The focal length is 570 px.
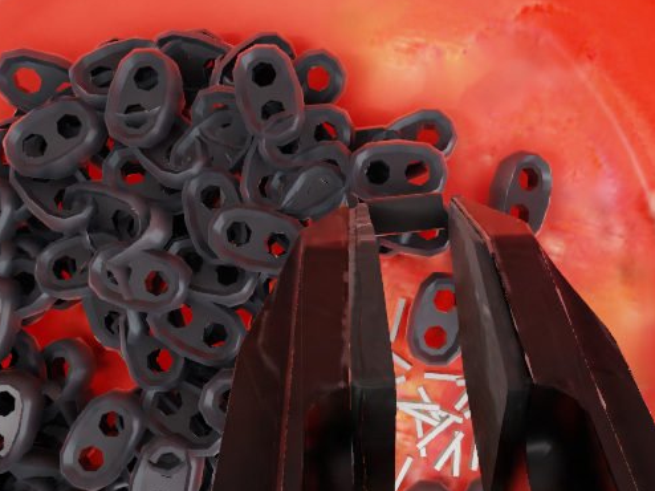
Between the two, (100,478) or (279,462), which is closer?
(279,462)

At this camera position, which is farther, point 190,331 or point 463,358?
point 190,331

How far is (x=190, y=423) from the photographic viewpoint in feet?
0.403

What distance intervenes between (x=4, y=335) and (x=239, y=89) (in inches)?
2.80

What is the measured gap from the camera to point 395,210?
0.104 metres

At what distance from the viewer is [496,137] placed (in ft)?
0.426

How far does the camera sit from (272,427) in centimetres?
6.2

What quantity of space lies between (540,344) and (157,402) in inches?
3.54

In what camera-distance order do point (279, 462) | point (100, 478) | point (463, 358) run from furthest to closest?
point (100, 478)
point (463, 358)
point (279, 462)

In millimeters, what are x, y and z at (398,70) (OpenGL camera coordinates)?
(17, 41, -132)

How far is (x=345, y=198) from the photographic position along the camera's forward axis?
0.121m

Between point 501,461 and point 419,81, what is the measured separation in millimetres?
91

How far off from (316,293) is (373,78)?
0.254 ft

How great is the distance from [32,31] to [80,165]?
0.124 feet

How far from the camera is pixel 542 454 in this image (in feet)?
0.195

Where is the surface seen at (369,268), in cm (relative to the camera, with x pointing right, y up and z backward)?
(0.5, -0.3, -7.4)

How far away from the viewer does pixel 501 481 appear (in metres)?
0.069

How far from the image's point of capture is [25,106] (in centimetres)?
12.5

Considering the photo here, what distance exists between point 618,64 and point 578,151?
0.81 inches

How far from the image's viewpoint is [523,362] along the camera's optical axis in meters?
0.060

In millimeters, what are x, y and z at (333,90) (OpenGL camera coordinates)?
(1, 35, -128)

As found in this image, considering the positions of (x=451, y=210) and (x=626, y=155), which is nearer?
(x=451, y=210)

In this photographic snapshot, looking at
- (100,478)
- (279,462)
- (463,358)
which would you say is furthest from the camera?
(100,478)
